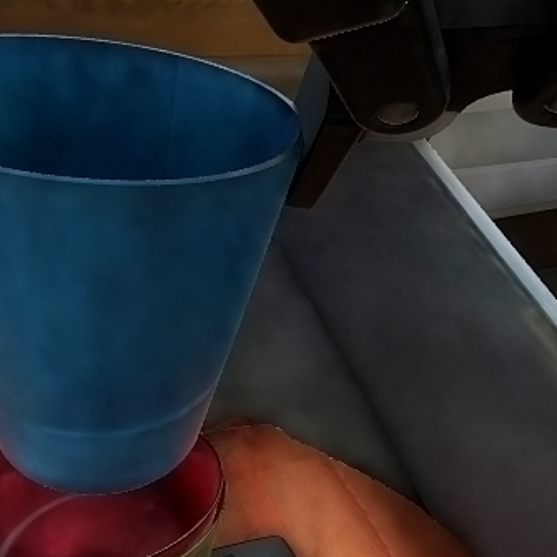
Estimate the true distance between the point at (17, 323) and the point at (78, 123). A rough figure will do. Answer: Roughly 3 inches in a straight line.
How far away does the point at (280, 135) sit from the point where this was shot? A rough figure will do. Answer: Roughly 5 inches.
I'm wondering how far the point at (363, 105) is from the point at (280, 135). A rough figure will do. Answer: That's roughly 2 inches.
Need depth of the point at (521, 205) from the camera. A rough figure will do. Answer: The depth is 62 inches.
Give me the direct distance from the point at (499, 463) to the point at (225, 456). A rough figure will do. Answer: Just about 6 inches.
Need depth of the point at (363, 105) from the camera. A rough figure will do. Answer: 3 inches.
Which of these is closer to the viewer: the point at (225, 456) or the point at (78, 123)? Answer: It's the point at (78, 123).
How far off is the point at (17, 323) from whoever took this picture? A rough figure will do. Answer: Close to 3 inches.
